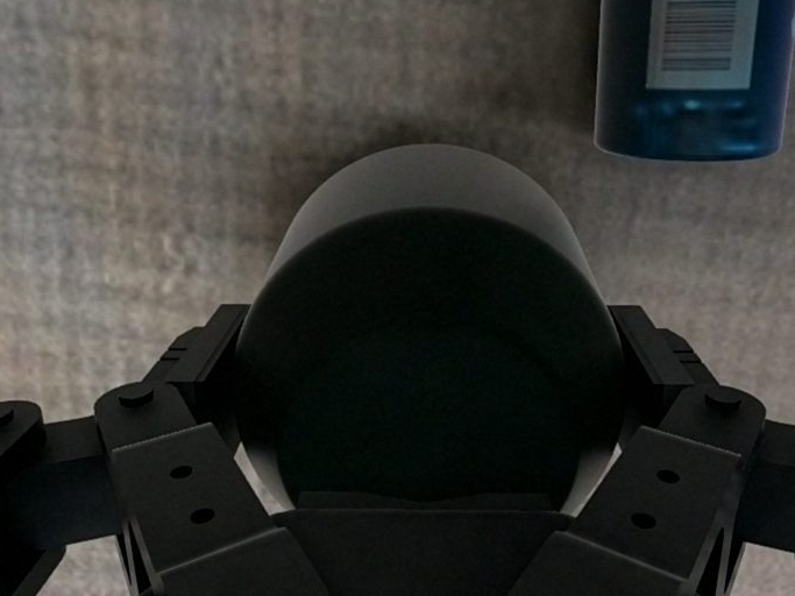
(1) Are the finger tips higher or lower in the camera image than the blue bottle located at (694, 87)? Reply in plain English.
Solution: The finger tips are lower in the camera image.
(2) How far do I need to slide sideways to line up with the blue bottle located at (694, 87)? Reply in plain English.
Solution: The lateral move that lines the hand up with the blue bottle is 2.1 inches to the right.
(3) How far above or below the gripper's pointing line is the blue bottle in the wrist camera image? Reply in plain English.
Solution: According to the wrist camera, the blue bottle sits relative to the claw's center line at 2.1 inches up.
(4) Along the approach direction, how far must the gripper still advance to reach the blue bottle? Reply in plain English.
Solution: Along the gripper's pointing direction, the blue bottle lies ahead of the fingertips by 0.3 inches.
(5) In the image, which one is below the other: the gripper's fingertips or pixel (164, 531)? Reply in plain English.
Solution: Pixel (164, 531) appears below the gripper's fingertips in the image.
